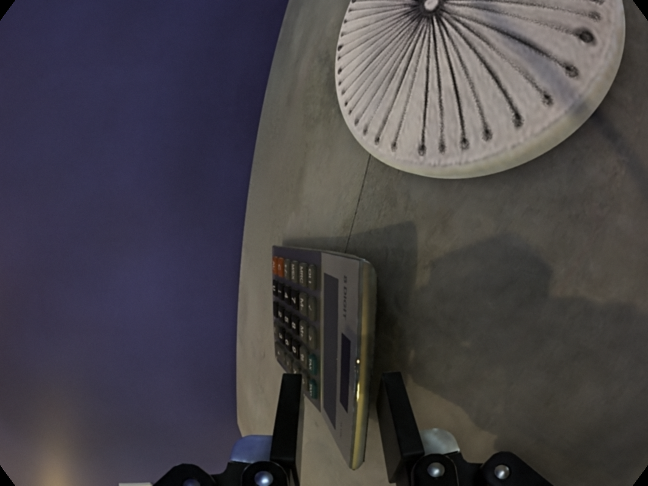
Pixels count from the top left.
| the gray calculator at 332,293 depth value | 12.1 centimeters |
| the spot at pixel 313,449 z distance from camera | 18.7 centimeters |
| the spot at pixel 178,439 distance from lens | 48.2 centimeters |
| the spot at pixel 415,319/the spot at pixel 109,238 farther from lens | the spot at pixel 109,238 |
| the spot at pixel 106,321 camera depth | 31.0 centimeters |
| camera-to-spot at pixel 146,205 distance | 29.0 centimeters |
